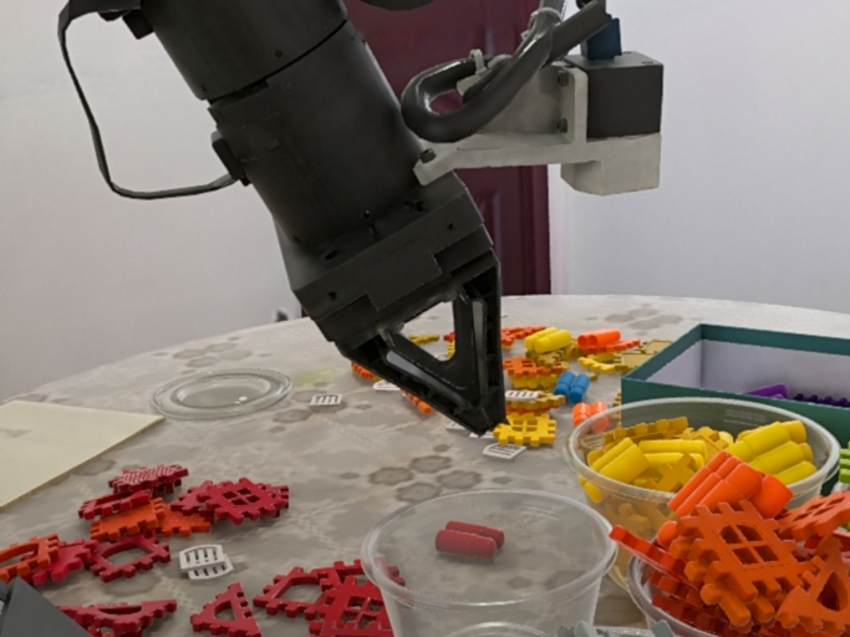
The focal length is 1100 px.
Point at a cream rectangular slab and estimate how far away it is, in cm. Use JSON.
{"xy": [31, 436], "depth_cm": 103.1}
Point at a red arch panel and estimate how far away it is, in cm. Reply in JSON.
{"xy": [126, 571], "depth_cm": 76.1}
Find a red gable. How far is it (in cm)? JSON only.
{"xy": [233, 594], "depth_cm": 72.3}
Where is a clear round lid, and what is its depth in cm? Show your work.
Pixel: (261, 390)
Endpoints: (149, 404), (293, 386)
Size in pixels = sqrt((293 - 149)**2 + (404 - 386)**2) = 145 px
True size ~ 14.2 cm
Distance = focal length * true size / size in pixels = 1100 * 14.2 / 145 = 107.7 cm
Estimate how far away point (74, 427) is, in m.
1.048
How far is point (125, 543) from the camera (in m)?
0.803
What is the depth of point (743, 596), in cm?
48.0
